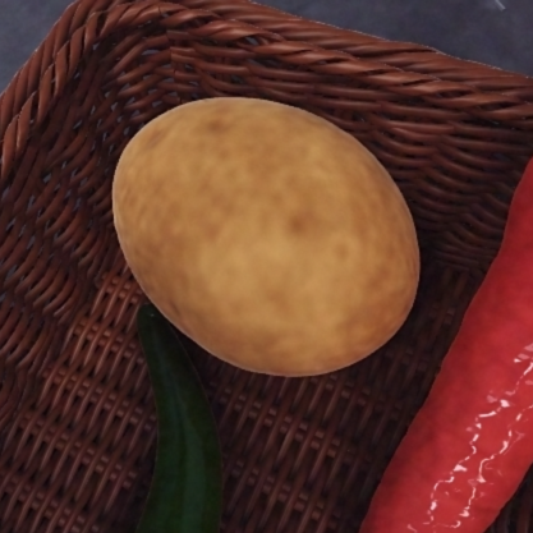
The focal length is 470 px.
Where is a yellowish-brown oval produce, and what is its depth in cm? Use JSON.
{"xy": [220, 210], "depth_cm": 10.5}
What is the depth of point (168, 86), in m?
0.159
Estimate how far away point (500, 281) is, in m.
0.102
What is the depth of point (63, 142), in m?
0.146
